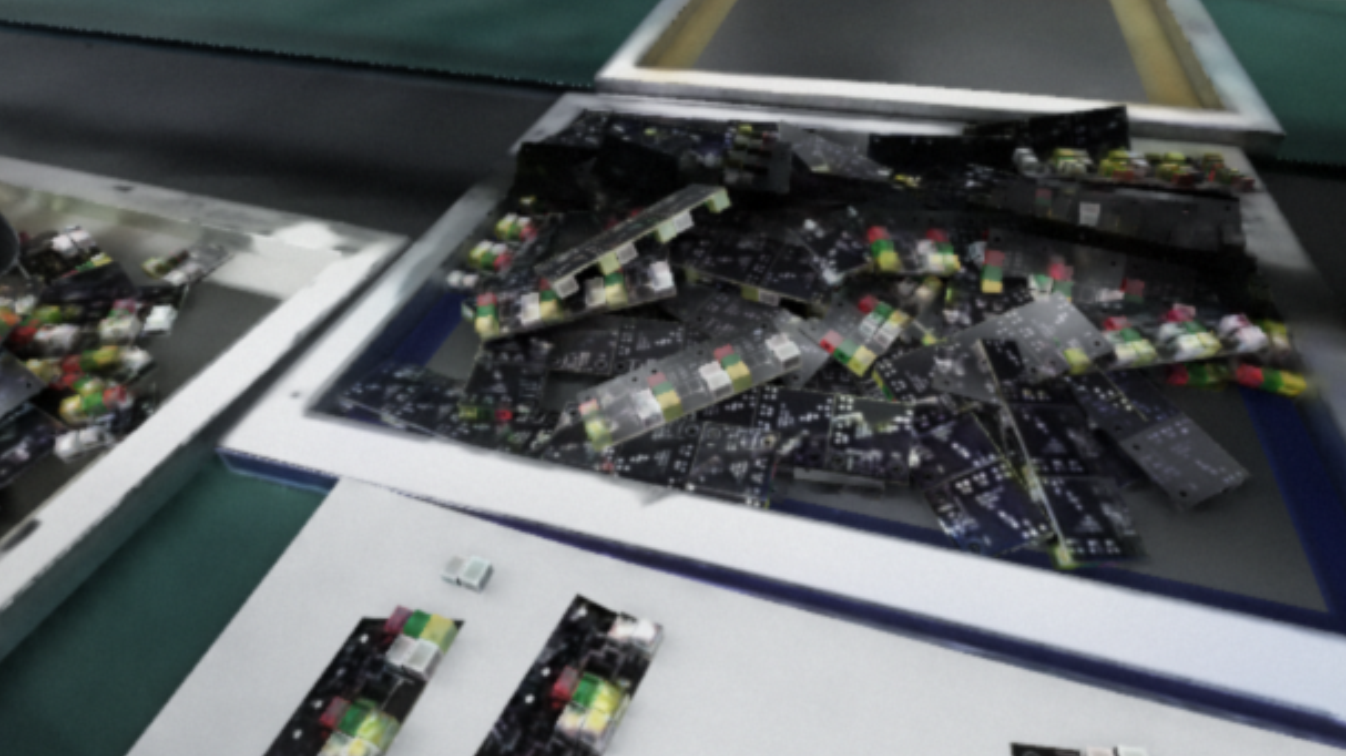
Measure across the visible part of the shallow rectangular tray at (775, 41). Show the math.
Real span ~ 51.8 cm
Edges: (661, 1), (1237, 58)
Span in pixels = sqrt((1237 - 661)**2 + (58 - 1)**2) = 579 px
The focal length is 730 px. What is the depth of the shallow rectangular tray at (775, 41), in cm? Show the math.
Distance from the camera = focal length * real span / span in pixels = 730 * 51.8 / 579 = 65.3 cm
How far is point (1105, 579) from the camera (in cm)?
29.0
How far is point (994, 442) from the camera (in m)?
0.326
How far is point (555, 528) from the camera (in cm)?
29.9
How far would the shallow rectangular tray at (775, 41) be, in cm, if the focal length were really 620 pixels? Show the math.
Distance from the camera = focal length * real span / span in pixels = 620 * 51.8 / 579 = 55.5 cm
